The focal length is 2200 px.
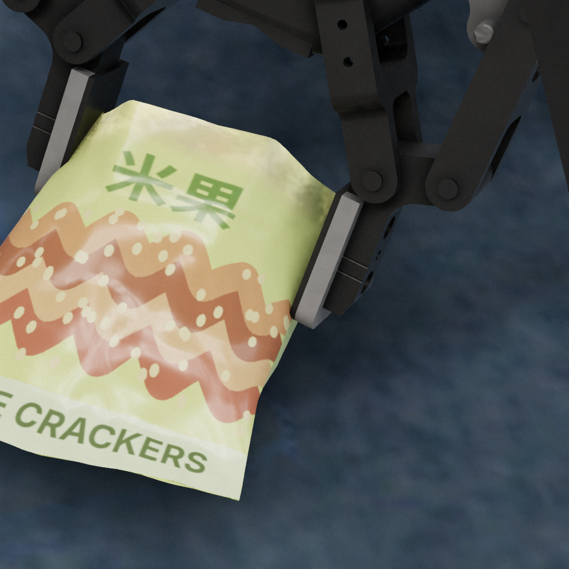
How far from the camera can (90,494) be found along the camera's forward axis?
0.58 m

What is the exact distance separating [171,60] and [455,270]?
0.369 feet

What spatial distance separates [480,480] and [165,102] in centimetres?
15.6

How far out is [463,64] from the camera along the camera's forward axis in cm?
68.5

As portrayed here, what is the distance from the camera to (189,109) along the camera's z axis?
0.66m

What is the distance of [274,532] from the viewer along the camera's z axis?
58.0 centimetres

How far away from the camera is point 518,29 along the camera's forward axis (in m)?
0.51

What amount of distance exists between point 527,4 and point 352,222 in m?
0.35

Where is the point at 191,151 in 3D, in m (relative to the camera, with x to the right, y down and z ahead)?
(-0.023, -0.033, 0.542)

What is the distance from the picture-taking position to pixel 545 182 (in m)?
0.66

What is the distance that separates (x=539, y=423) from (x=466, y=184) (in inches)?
4.26

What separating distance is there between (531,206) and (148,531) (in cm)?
16.1

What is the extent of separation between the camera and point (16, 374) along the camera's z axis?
21.21 inches

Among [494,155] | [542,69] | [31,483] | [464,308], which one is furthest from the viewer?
[464,308]

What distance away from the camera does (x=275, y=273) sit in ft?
1.80

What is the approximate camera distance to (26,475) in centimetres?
58.3

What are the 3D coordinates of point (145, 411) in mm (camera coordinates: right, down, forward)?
(-34, 31, 536)

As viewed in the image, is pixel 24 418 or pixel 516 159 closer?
pixel 24 418

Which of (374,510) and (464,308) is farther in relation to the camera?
(464,308)

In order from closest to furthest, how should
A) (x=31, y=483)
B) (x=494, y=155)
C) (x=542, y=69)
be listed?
1. (x=542, y=69)
2. (x=494, y=155)
3. (x=31, y=483)

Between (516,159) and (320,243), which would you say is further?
(516,159)

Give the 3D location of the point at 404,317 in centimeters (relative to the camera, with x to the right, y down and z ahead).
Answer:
(3.4, 0.9, 62.6)

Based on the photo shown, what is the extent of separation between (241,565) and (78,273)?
0.09 meters
